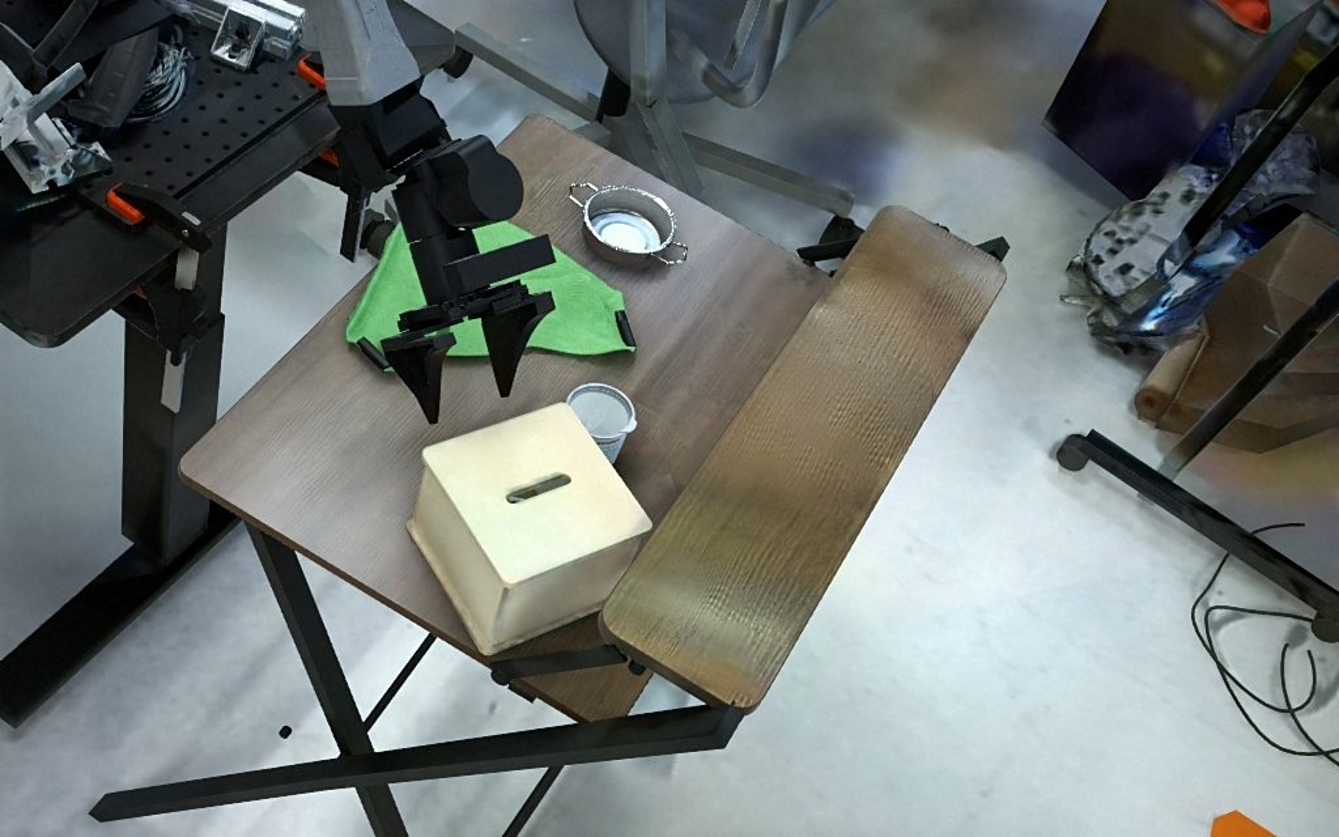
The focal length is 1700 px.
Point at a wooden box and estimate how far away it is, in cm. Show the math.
Location: (572, 568)
Opposite edges: (471, 431), (583, 615)
Apparent span = √((583 − 471)² + (615 − 431)²) = 215 px
Real span ≈ 18.9 cm
Depth = focal length × real span ÷ apparent span = 1700 × 18.9 ÷ 215 = 149.4 cm
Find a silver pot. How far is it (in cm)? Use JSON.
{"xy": [629, 242], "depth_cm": 178.8}
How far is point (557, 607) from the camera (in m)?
1.447
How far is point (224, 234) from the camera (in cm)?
179.1
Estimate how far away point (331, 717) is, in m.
1.642
